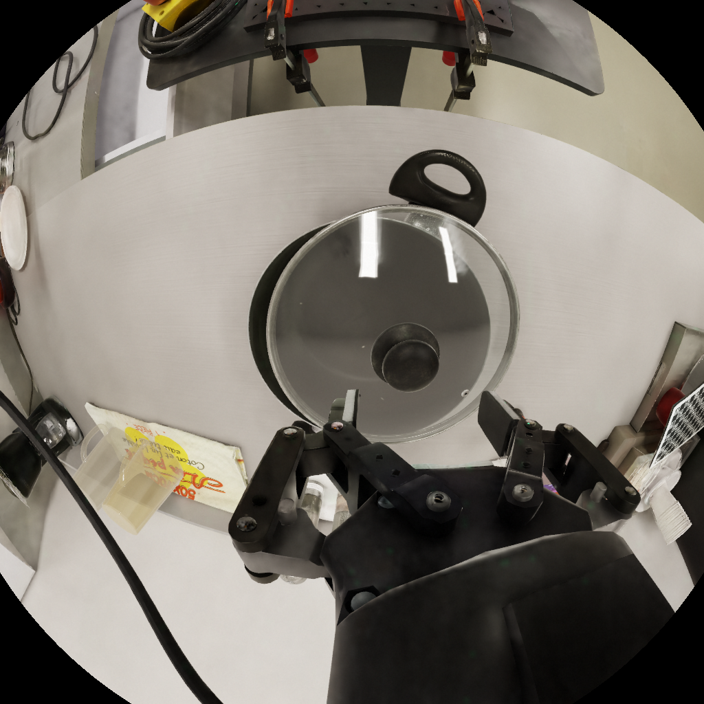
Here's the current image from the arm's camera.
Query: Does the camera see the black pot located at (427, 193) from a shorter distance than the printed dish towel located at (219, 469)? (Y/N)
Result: Y
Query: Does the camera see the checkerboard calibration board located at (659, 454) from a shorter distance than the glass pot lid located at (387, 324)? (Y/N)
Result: N
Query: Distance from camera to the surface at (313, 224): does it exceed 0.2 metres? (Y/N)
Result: Y
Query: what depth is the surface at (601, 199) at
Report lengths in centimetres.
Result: 24.5 centimetres
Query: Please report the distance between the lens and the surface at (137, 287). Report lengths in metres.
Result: 0.371 metres
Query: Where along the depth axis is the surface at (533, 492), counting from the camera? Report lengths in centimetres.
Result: 6.2 centimetres
